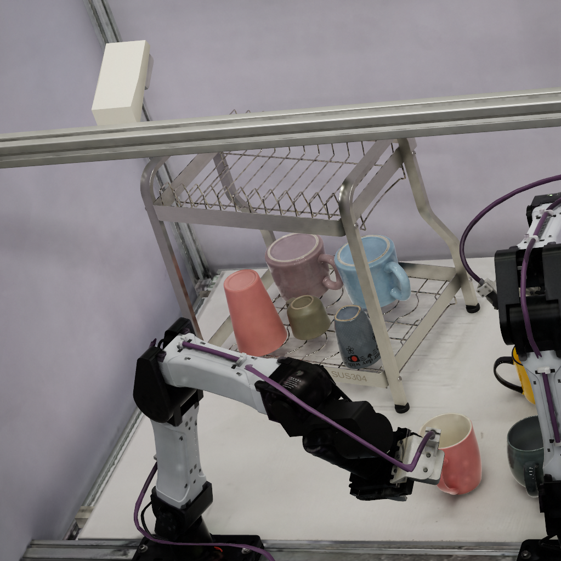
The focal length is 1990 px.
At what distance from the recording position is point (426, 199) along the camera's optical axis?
10.384ft

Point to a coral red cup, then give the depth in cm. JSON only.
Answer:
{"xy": [250, 333], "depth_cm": 330.9}

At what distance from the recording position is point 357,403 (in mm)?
2541

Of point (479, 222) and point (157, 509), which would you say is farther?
point (479, 222)

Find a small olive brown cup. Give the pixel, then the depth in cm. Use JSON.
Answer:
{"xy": [313, 318], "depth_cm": 330.8}

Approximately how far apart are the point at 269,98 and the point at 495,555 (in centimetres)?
98.2

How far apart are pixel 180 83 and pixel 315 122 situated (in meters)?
1.425

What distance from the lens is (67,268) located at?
332.9 centimetres

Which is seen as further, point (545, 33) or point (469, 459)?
point (545, 33)

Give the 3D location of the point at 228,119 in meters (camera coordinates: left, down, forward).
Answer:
(0.056, -0.174, 2.153)

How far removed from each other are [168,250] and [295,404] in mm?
763

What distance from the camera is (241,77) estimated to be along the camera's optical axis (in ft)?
11.292

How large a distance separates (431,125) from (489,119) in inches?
2.46

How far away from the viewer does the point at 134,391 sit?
2.744m

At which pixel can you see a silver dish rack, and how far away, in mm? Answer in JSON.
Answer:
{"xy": [346, 224], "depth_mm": 2994}

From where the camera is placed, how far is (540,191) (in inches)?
133.63

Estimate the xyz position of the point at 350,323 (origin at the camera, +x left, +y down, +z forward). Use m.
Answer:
(-0.112, 0.069, 3.181)

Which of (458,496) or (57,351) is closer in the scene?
(458,496)

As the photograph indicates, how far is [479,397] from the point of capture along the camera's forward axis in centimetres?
315.6

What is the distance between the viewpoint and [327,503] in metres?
3.052
